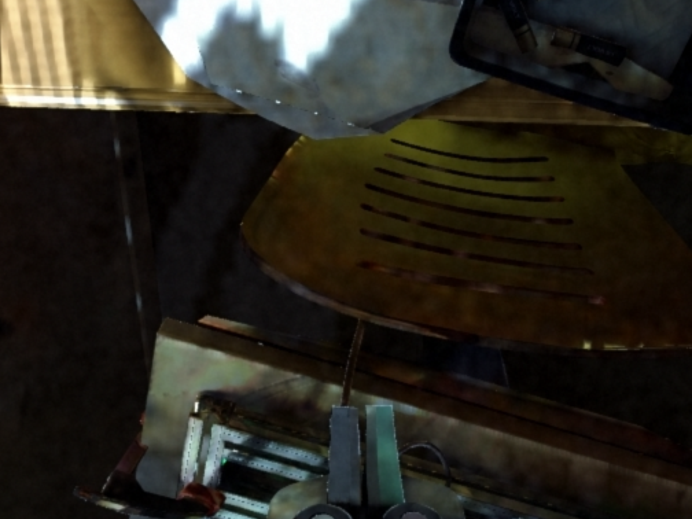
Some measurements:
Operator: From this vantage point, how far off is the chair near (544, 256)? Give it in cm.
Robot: ~56.4 centimetres
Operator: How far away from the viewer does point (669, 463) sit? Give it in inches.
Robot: ~23.3 inches
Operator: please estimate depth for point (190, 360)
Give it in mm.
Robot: ~582 millimetres
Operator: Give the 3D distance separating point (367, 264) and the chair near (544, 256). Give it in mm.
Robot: ~172 millimetres
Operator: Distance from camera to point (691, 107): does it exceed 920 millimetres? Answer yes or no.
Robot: no
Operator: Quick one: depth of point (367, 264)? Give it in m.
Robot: ~0.510 metres
